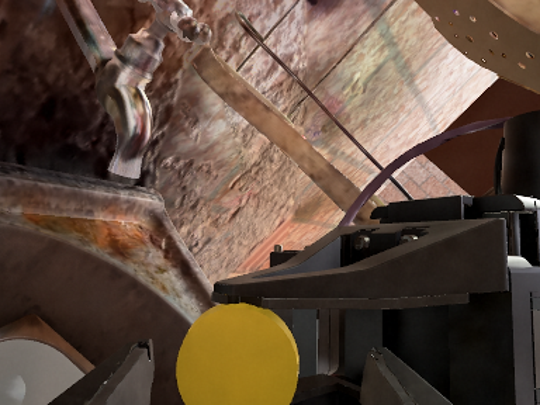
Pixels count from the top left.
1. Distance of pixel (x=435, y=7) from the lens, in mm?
Seen from the camera, pixel (x=435, y=7) lies at a depth of 479 mm.
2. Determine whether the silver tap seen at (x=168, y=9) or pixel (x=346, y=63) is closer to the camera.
For the silver tap seen at (x=168, y=9) versus pixel (x=346, y=63), closer to the camera is the silver tap seen at (x=168, y=9).
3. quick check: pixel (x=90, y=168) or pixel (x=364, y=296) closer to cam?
Out of pixel (x=90, y=168) and pixel (x=364, y=296), closest to the camera is pixel (x=364, y=296).
